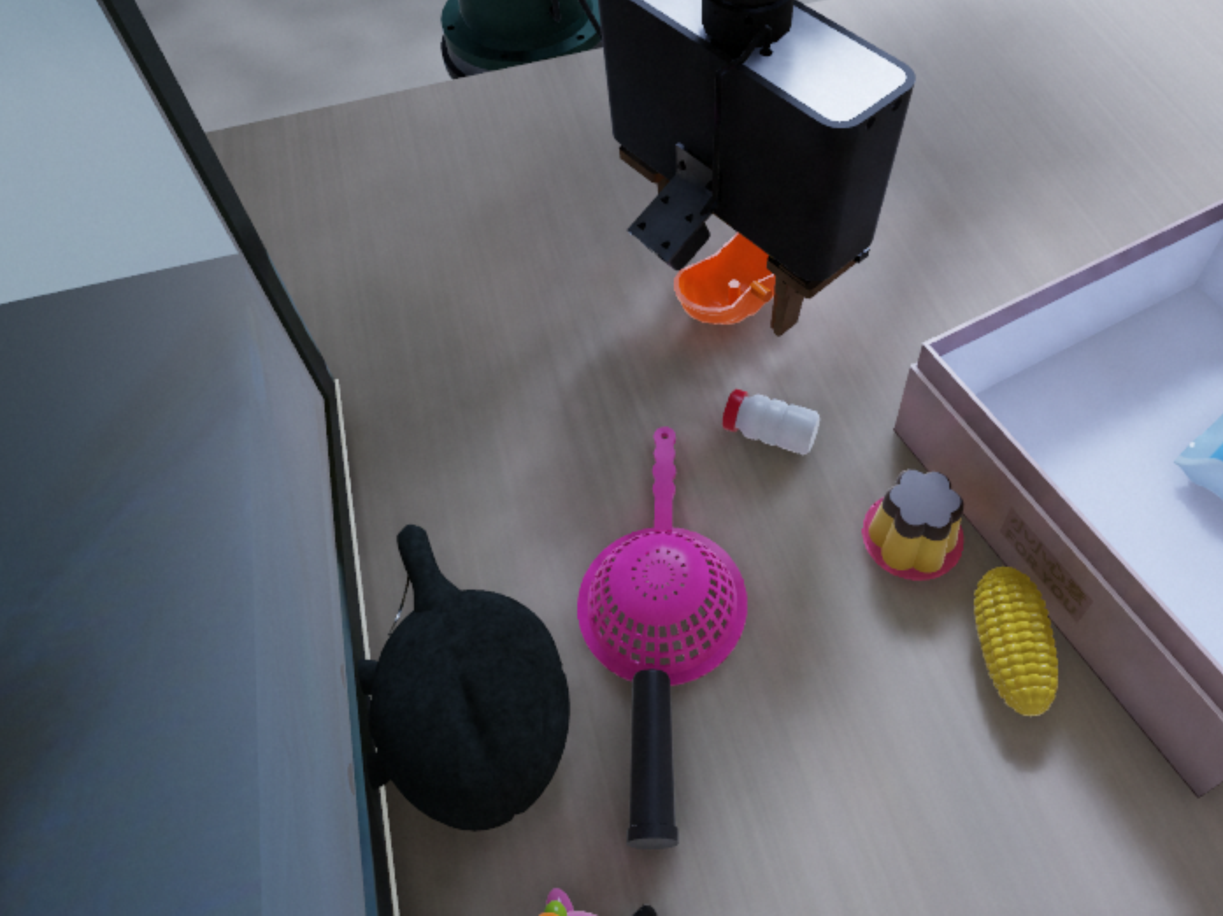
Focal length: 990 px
The span of the yellow toy corn along its longest direction is 6.2 centimetres.
Edge to edge, the yellow toy corn spans 2.9 centimetres.
The true width of the yellow pudding toy near [911, 523] is 4.5 centimetres.
The straight-line distance between the white toy bottle near [795, 429] and the pink toy strainer near [672, 541] is 8.6 centimetres.
